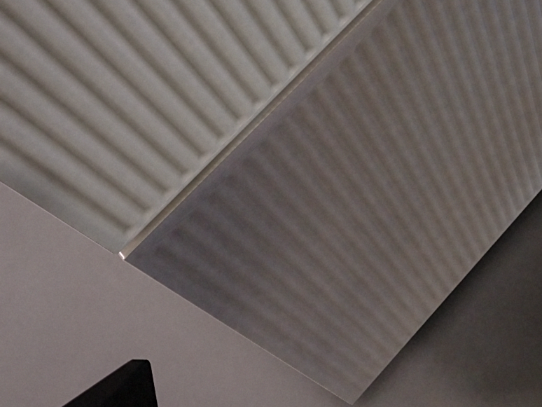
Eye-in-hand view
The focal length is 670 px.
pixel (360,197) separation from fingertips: 10.3 centimetres
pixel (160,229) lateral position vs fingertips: left: 5.0 centimetres
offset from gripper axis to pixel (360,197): left: 0.4 centimetres, down: 1.9 centimetres
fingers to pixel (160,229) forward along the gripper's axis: 5.3 centimetres
